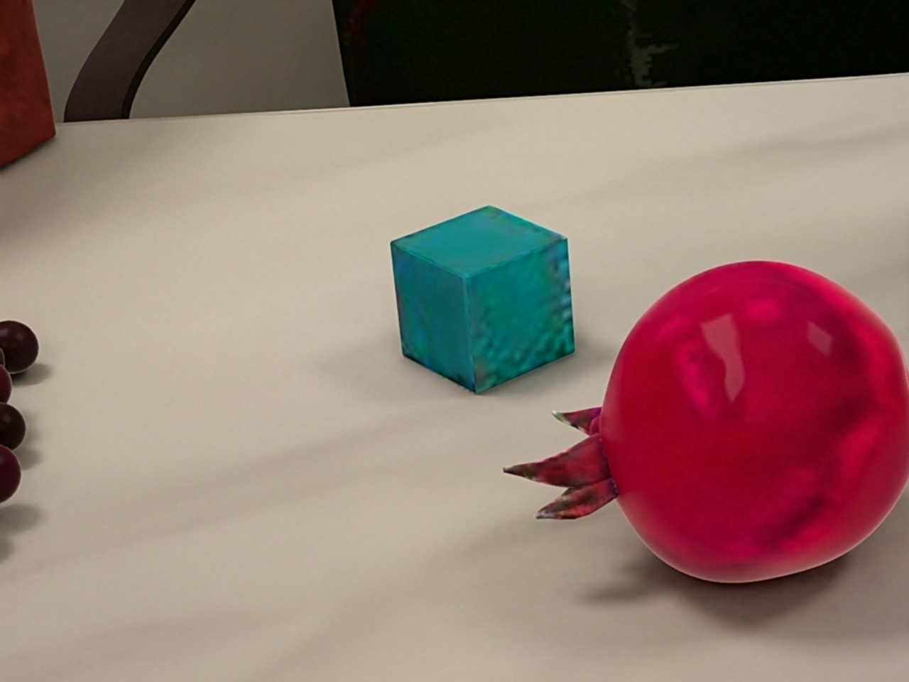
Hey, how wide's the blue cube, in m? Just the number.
0.056

